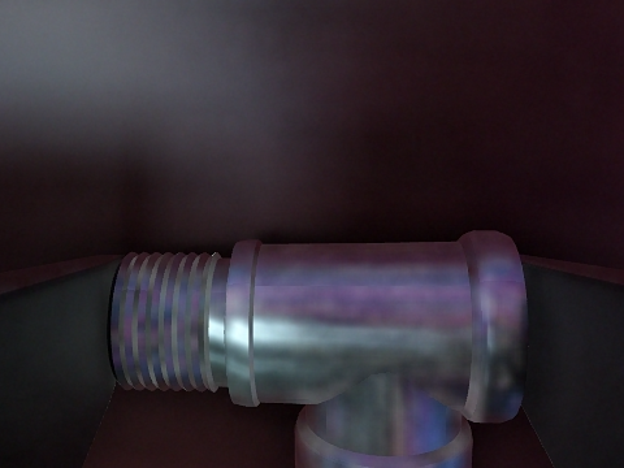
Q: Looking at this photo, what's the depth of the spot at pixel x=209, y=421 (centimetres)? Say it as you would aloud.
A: twelve centimetres
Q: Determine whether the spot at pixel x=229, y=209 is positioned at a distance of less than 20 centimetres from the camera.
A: yes
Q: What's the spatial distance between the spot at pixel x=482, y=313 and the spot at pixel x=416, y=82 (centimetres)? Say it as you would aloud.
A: four centimetres
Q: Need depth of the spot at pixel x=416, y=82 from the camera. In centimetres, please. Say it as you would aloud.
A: eleven centimetres
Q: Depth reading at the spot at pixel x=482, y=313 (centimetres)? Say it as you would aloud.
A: nine centimetres
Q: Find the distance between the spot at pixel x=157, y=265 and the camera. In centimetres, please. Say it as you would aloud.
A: ten centimetres
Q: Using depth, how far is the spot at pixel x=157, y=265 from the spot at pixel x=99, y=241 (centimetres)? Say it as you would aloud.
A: two centimetres
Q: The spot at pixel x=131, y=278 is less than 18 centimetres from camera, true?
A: yes
